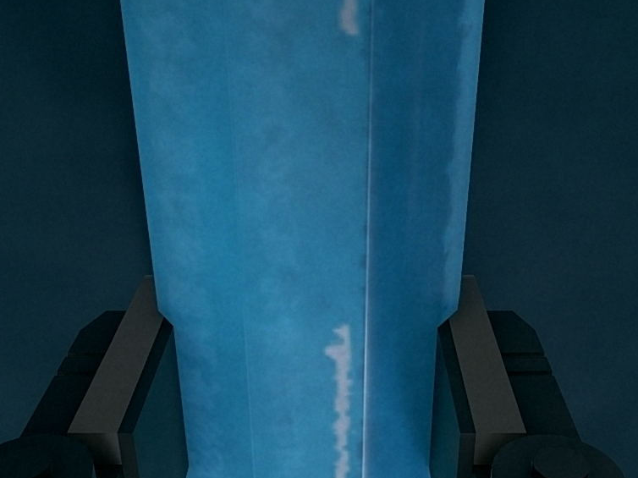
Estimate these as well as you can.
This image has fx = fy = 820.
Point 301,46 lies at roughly 8cm from the camera.
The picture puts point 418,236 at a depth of 9cm.
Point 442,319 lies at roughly 10cm from the camera.
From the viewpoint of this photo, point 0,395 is 16cm away.
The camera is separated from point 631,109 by 13cm.
